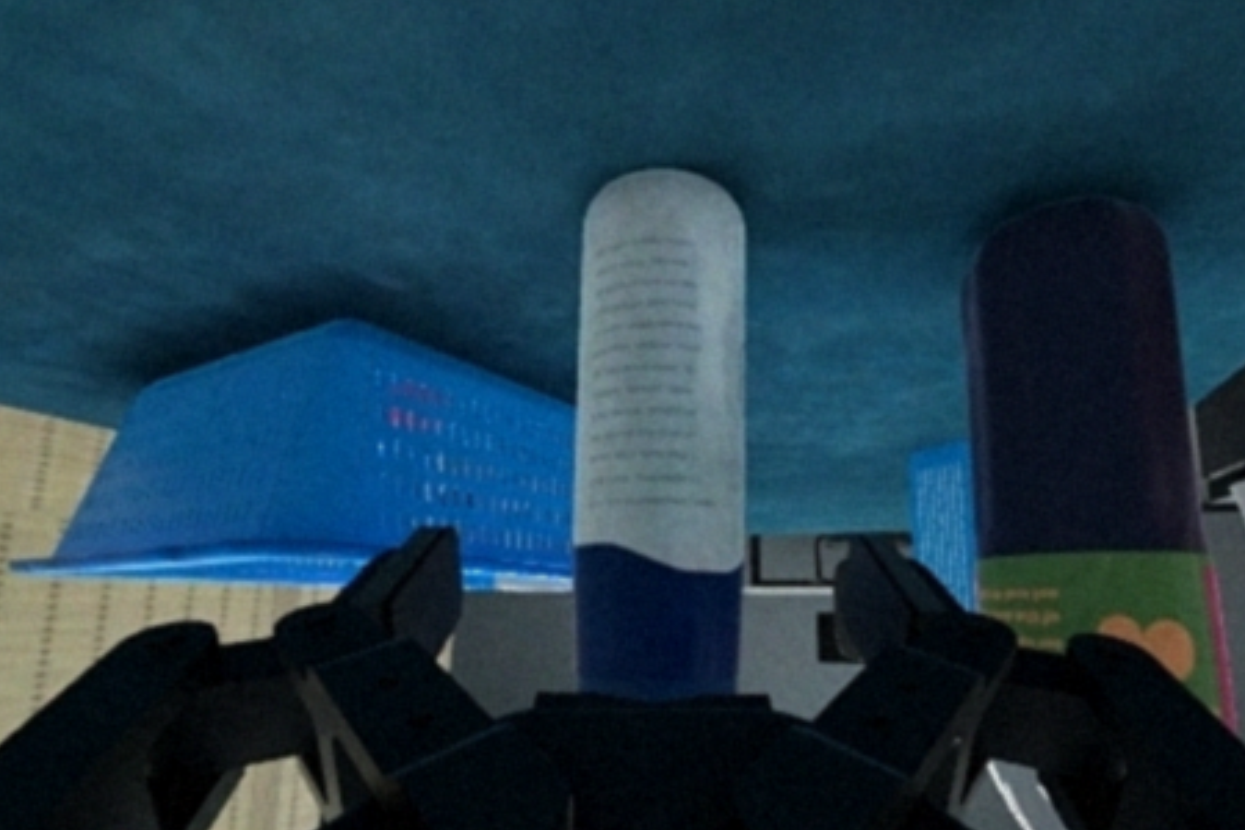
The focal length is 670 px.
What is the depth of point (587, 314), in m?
0.192
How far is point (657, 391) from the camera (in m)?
0.177
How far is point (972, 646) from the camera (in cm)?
10.1
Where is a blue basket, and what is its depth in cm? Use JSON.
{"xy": [275, 427], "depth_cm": 27.3}
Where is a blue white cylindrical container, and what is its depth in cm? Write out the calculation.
Position in the image: (676, 430)
Opposite edges: (658, 168), (658, 680)
Size in pixels = 680 - 168 = 512 px
True size ≈ 13.8 cm
Depth = focal length × true size / size in pixels = 670 × 13.8 / 512 = 18.1 cm
